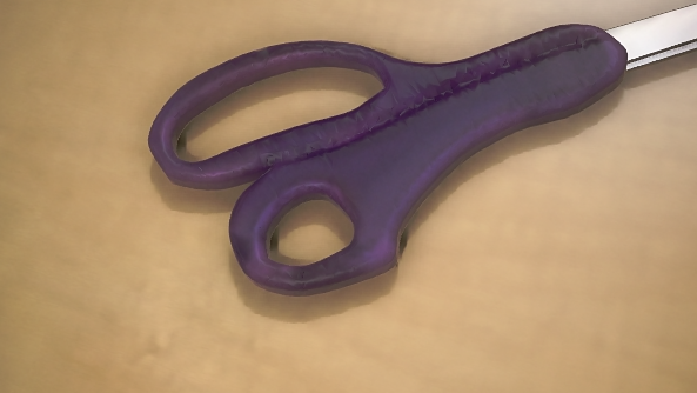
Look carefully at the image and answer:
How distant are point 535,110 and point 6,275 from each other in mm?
139

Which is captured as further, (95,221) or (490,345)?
(95,221)

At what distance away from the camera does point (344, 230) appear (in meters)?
0.341

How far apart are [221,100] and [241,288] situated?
5.2 centimetres

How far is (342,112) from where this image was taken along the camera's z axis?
0.353 m

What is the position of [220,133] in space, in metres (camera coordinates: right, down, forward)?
(-0.033, -0.016, 0.355)

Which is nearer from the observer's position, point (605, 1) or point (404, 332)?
point (404, 332)

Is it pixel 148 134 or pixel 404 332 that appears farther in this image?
pixel 148 134

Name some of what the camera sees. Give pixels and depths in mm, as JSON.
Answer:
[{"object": "purple scissors", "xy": [414, 115], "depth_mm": 339}]

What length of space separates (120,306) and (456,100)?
0.097m

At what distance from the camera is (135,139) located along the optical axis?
0.358m

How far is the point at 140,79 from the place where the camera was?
36.4 cm

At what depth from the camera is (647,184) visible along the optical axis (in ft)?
1.098

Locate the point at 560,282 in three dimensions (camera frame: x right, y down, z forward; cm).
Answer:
(5.1, 2.1, 32.9)

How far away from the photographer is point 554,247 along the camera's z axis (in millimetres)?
332

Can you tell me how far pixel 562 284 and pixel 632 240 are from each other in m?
0.020

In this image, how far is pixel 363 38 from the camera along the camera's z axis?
14.16 inches

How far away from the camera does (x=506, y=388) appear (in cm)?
32.1
